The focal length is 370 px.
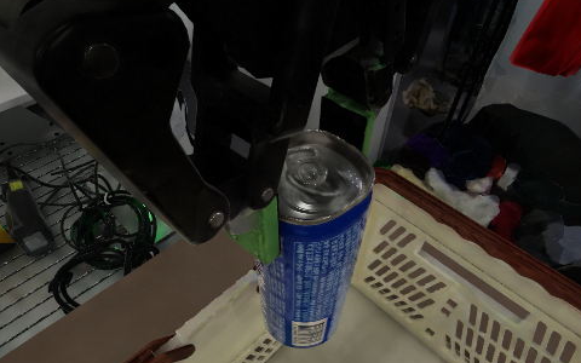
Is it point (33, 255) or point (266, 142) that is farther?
point (33, 255)

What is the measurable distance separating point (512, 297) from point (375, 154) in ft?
5.207

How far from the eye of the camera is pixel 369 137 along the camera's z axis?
0.155 metres

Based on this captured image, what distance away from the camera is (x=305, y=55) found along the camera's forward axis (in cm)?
8.3

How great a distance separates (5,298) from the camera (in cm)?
62.4

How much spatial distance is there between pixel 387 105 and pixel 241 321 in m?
1.498

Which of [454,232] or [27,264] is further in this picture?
[27,264]

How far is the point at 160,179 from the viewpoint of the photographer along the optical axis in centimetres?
7.2

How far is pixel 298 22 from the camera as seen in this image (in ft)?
0.258

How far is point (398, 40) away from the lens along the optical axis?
117mm

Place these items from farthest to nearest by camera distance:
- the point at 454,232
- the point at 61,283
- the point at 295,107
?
the point at 61,283 > the point at 454,232 > the point at 295,107

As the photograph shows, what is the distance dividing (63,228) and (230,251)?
0.380 m

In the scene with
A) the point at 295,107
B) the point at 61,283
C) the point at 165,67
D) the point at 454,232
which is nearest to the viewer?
the point at 165,67

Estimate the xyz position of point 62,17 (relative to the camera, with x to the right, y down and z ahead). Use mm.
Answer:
(-29, -20, 50)

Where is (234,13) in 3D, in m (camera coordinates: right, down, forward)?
(-0.010, -0.031, 0.073)

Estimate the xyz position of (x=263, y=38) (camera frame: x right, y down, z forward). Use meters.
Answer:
(-0.006, -0.030, 0.082)

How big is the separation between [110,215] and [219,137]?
0.687m

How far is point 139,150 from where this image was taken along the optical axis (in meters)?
0.066

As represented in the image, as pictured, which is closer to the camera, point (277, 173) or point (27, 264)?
point (277, 173)

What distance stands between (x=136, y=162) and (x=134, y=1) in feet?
0.082

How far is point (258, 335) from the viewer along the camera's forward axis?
339 mm

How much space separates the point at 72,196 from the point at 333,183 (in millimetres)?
793

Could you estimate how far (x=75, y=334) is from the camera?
0.445 meters
